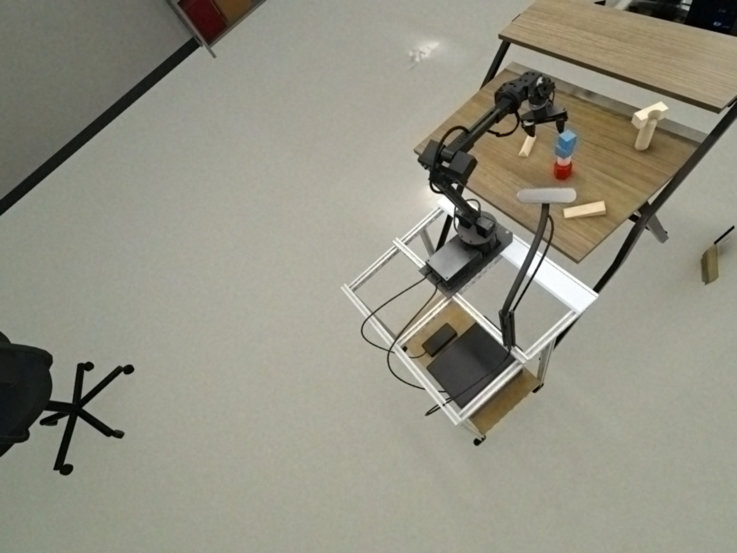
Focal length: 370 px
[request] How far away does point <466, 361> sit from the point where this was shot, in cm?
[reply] around 113.0 centimetres
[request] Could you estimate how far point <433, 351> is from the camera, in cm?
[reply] around 144.7 centimetres
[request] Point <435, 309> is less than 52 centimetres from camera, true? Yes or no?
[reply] no
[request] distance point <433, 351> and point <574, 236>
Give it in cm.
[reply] around 69.9 centimetres
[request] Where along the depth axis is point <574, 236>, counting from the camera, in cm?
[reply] around 92.8 centimetres
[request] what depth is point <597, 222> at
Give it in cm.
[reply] around 92.3 centimetres
